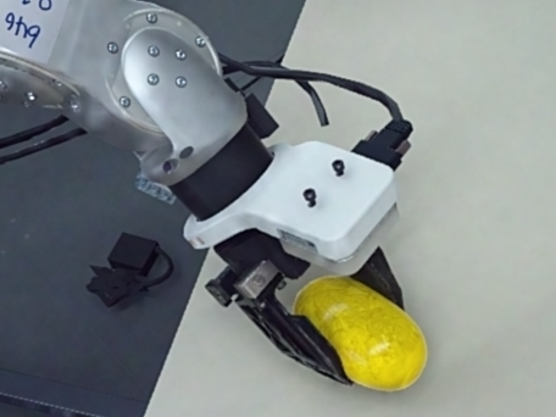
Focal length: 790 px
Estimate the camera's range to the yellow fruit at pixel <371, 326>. 39.3 centimetres
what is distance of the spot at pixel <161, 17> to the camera 35.8 centimetres
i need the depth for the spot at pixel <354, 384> 42.2 centimetres
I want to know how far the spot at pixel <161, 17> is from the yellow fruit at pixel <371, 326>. 17.6 centimetres
